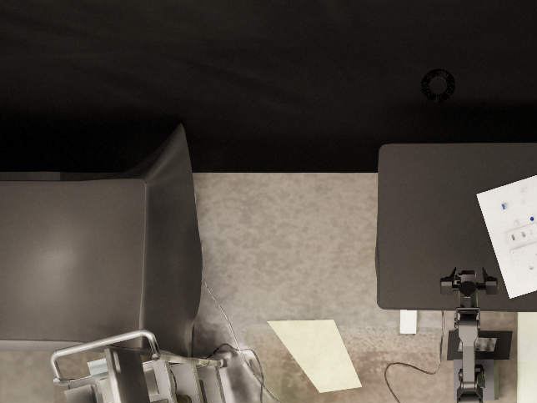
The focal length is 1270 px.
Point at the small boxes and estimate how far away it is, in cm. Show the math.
Position in the image: (90, 402)
Edge pixels: (66, 402), (98, 396)
Span in pixels = √((98 − 66)² + (402 − 396)²) = 33 px
True span ≈ 11.1 cm
Depth = focal length × true span ÷ span in pixels = 1270 × 11.1 ÷ 33 = 427.2 cm
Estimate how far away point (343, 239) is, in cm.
543.0
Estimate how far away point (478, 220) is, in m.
4.476
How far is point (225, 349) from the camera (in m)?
5.454
